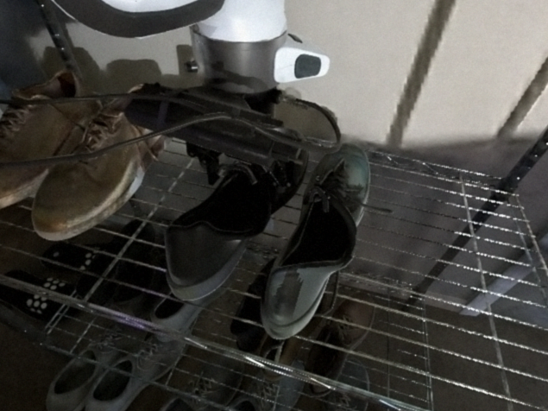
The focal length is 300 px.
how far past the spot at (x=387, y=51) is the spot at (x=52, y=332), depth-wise 45.8 cm
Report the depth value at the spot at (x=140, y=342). 89.1 cm
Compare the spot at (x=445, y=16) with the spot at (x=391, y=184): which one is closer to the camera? The spot at (x=445, y=16)
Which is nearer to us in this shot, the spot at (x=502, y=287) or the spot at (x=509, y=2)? The spot at (x=509, y=2)
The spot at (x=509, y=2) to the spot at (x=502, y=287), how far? 74.2 cm
